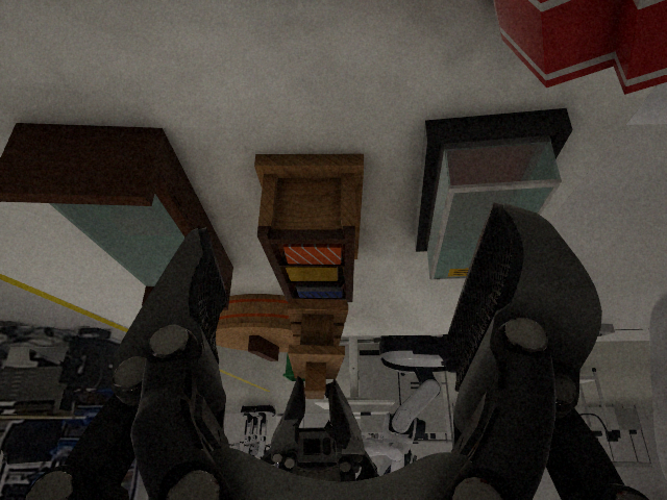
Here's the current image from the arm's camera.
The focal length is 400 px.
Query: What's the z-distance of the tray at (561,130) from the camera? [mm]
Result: 219 mm
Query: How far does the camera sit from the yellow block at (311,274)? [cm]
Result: 31.2 cm
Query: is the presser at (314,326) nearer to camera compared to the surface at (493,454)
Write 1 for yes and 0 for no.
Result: 0
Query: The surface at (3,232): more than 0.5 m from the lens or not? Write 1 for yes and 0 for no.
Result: 0
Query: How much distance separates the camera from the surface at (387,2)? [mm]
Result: 172 mm
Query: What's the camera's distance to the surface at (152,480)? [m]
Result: 0.060 m
